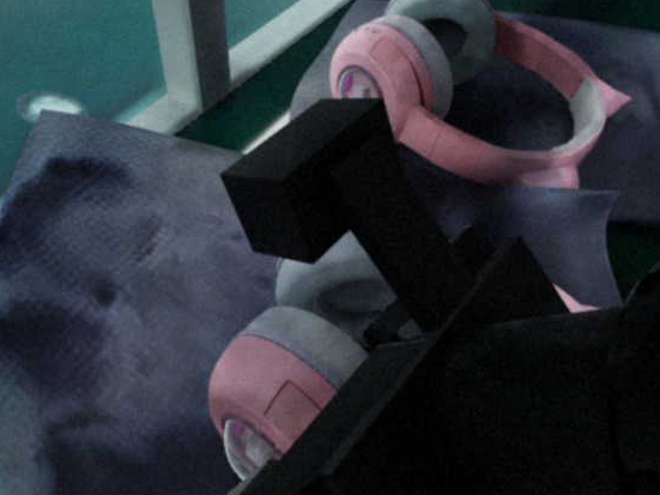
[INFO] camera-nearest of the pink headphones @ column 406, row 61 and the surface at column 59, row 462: The surface at column 59, row 462.
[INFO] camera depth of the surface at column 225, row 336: 374 mm.
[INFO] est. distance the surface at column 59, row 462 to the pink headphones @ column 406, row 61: 321 mm.
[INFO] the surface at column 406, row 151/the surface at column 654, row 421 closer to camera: The surface at column 654, row 421.
